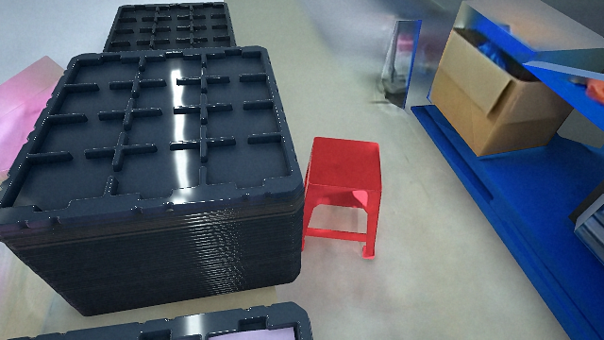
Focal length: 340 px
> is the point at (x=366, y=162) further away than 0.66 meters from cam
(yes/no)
Yes
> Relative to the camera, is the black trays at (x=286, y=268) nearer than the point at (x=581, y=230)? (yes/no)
Yes
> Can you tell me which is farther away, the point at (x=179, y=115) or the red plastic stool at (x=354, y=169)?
Out of the point at (x=179, y=115) and the red plastic stool at (x=354, y=169), the one further from the camera is the red plastic stool at (x=354, y=169).
